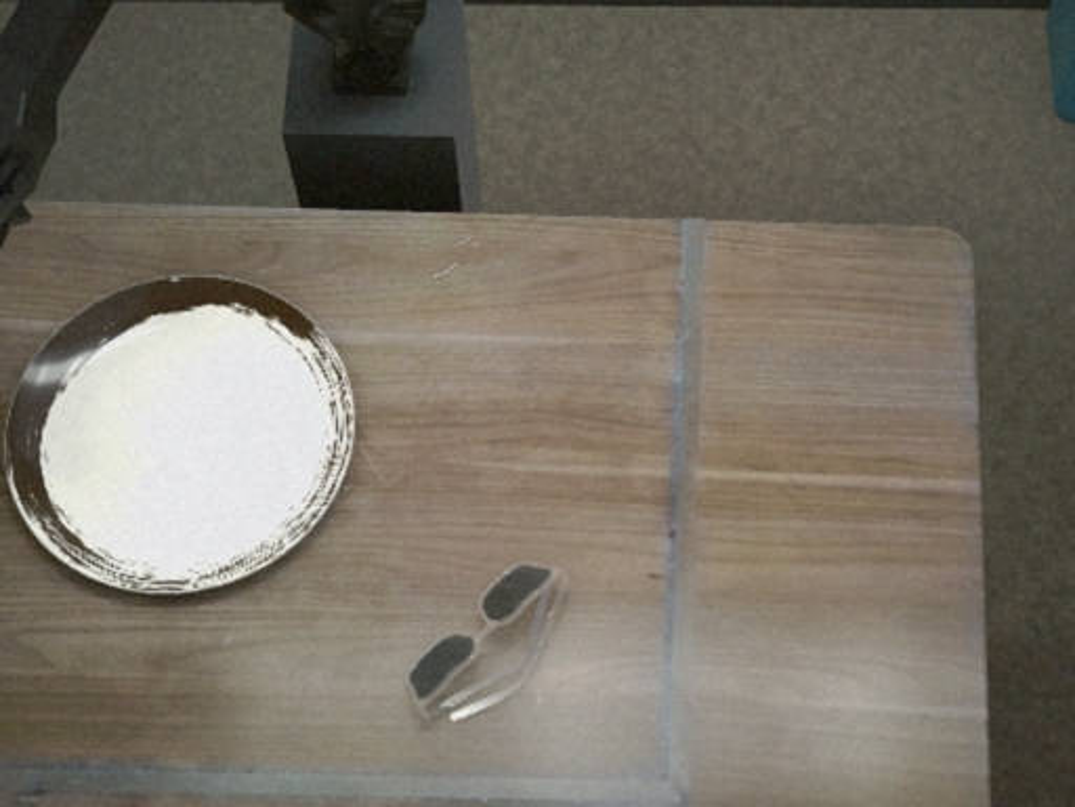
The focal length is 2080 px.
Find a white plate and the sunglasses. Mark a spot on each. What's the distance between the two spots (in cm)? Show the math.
White plate: pixel (244, 391), depth ≈ 157.8 cm
Sunglasses: pixel (498, 612), depth ≈ 147.3 cm
Difference across the image ≈ 25.0 cm
Depth difference = 157.8 − 147.3 = 10.5 cm
Total distance = √(difference across the image² + depth difference²) = √(25.0² + 10.5²) = 27.1 cm
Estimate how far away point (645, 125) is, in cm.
270.3
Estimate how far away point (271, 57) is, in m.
2.763
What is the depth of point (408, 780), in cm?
144.7
